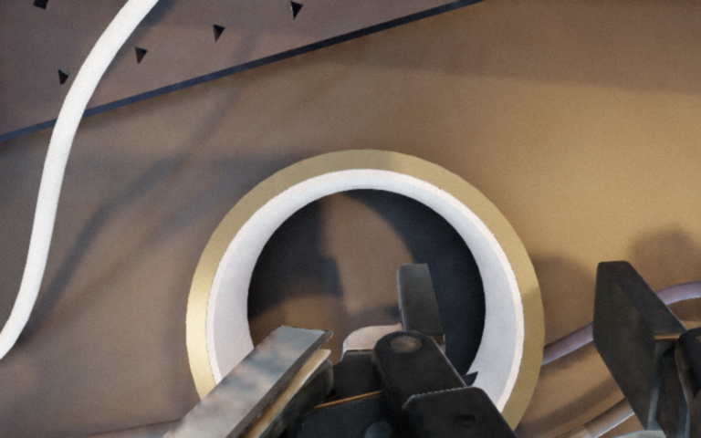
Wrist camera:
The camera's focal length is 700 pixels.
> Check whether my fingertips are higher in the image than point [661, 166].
No.
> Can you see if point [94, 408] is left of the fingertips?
Yes
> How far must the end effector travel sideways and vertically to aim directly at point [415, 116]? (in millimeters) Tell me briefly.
21 mm to the left and 31 mm up.
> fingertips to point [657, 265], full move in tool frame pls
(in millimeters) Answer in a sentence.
Move the gripper 56 mm to the right, 13 mm down and 52 mm forward.
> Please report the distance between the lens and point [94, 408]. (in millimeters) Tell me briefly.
About 226 mm from the camera.
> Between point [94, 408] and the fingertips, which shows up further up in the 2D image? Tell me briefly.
In the 2D image, the fingertips appear further up.
